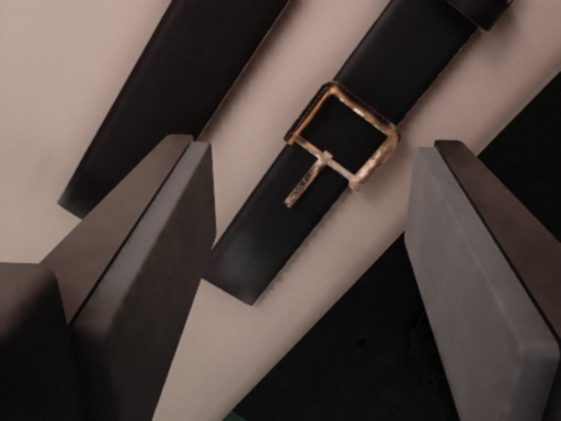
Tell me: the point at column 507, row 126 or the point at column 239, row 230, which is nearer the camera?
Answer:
point at column 239, row 230
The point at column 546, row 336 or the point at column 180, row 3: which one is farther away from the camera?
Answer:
point at column 180, row 3
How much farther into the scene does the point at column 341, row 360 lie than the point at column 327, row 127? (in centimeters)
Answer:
49.8
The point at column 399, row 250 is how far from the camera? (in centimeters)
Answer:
56.2
